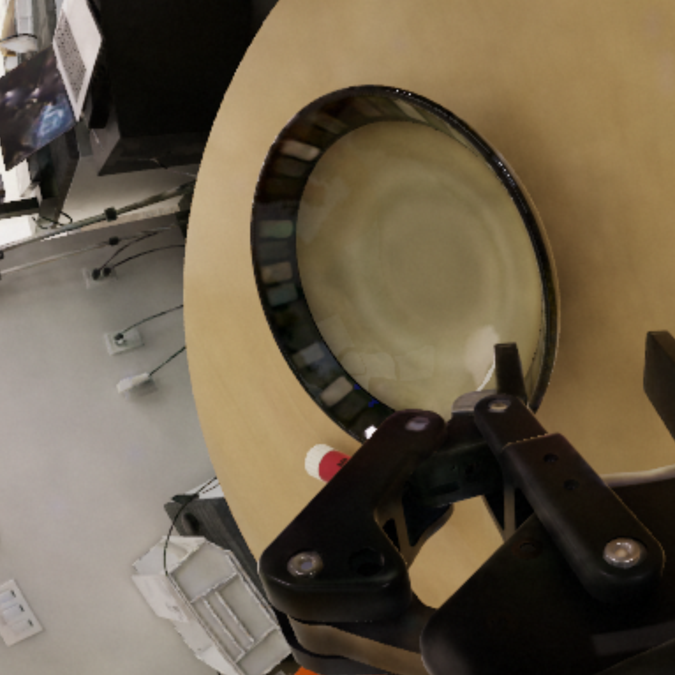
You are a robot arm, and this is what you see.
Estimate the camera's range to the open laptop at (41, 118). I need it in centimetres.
118.1

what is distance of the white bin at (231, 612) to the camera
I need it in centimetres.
118.2

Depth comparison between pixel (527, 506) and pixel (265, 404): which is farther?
pixel (265, 404)

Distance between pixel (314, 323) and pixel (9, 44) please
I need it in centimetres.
171.6

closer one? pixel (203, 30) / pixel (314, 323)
pixel (314, 323)

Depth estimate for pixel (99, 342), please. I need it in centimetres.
162.4

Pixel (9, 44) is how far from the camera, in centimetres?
135.9

